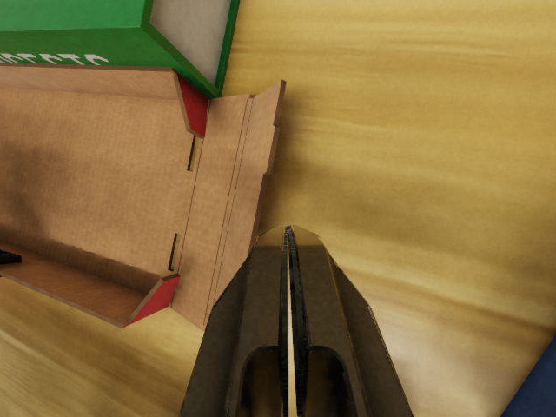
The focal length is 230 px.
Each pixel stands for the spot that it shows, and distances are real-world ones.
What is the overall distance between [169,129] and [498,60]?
0.187 metres

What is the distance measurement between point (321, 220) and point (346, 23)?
0.368 ft

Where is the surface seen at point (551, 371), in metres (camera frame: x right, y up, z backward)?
(0.111, -0.066, -0.094)

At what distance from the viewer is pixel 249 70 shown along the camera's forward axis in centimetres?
14.9

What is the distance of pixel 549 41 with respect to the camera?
10.6 centimetres

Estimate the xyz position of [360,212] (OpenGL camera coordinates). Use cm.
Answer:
(4.5, -0.2, -12.6)

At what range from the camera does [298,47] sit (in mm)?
140

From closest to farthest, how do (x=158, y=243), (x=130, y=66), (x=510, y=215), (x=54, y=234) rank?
(x=510, y=215) < (x=130, y=66) < (x=158, y=243) < (x=54, y=234)

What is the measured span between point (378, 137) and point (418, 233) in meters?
0.054

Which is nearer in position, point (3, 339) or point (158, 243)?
point (158, 243)

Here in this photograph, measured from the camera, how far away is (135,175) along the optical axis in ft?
0.550

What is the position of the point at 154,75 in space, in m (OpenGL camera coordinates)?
(-0.068, 0.073, -0.130)

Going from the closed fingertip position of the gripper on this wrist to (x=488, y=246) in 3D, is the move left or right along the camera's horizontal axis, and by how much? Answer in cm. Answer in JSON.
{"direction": "right", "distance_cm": 9.5}

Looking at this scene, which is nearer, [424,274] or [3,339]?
[424,274]

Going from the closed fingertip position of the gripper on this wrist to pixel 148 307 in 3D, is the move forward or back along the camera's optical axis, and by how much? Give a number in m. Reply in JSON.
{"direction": "forward", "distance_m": 0.041}

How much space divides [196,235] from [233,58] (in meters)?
0.117

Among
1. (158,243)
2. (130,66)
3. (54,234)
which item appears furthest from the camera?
(54,234)

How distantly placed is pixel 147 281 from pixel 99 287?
1.22 inches

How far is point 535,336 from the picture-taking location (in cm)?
10.3

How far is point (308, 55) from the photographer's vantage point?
138 millimetres

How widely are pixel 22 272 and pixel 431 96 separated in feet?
0.887

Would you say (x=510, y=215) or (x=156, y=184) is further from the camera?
(x=156, y=184)

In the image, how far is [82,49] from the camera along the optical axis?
12.2 cm

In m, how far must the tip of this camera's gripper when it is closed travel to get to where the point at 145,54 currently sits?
0.110

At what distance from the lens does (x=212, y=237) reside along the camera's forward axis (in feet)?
0.457

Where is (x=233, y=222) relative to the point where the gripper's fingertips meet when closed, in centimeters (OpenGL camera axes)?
(-2.7, 0.1, -3.7)

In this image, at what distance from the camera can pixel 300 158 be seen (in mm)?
137
